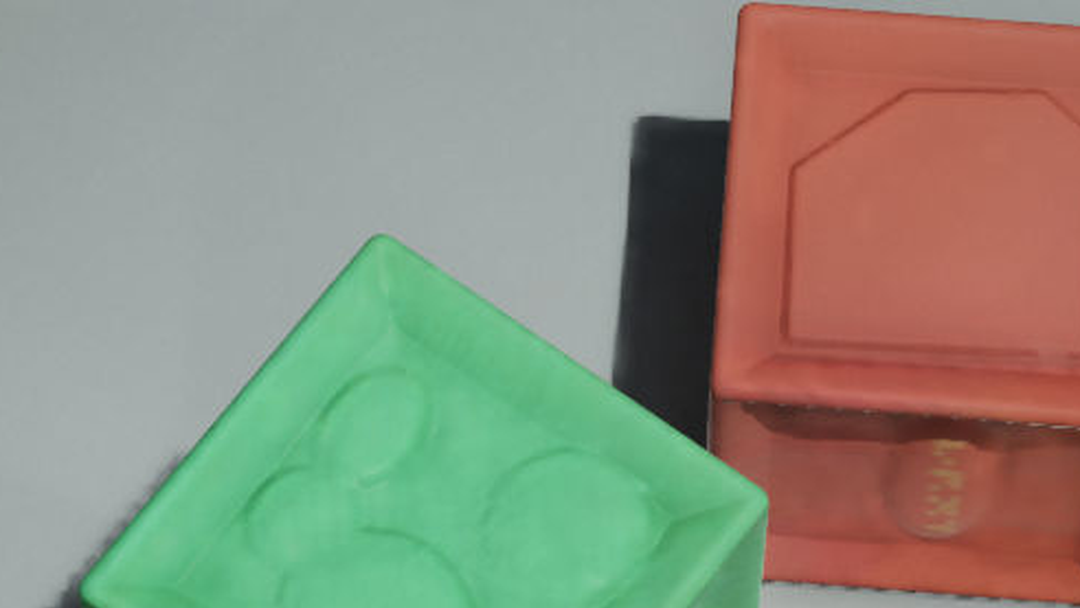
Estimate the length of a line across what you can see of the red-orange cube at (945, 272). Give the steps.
Real size ≈ 7.4 cm
Edges: (921, 592), (965, 17)
Size in pixels = √((965 - 921)² + (592 - 17)²) = 577 px
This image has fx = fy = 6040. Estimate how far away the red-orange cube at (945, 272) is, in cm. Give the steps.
Distance from the camera = focal length · real size / size in pixels = 6040 · 7.4 / 577 = 77.5 cm
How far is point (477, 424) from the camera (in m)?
0.654
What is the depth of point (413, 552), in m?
0.647
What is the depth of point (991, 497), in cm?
73.9
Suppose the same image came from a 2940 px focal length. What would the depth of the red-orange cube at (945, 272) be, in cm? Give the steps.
Distance from the camera = focal length · real size / size in pixels = 2940 · 7.4 / 577 = 37.7 cm
